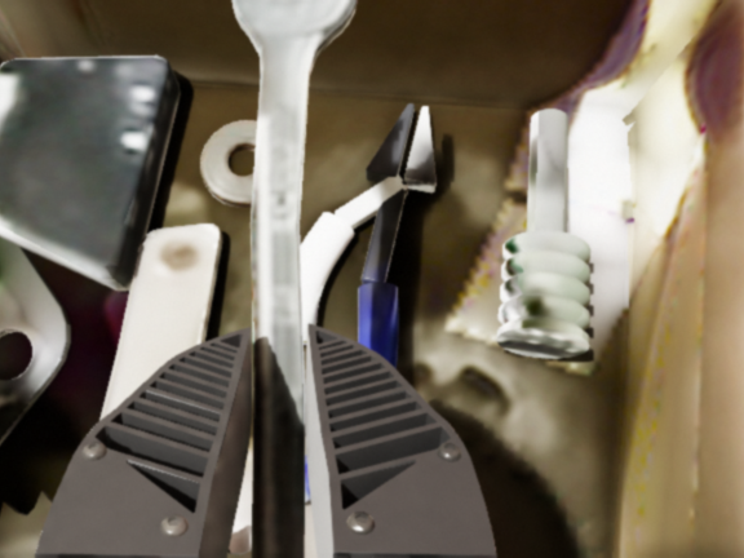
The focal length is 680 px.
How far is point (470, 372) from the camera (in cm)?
24.9
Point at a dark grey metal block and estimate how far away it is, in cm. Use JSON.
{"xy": [30, 147], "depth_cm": 26.9}
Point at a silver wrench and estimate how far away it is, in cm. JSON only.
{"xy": [278, 478], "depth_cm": 14.9}
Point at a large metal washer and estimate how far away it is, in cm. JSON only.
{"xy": [229, 193], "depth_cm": 27.6}
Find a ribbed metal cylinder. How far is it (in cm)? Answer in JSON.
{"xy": [556, 299], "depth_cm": 22.1}
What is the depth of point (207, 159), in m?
0.282
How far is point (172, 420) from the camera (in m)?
0.120
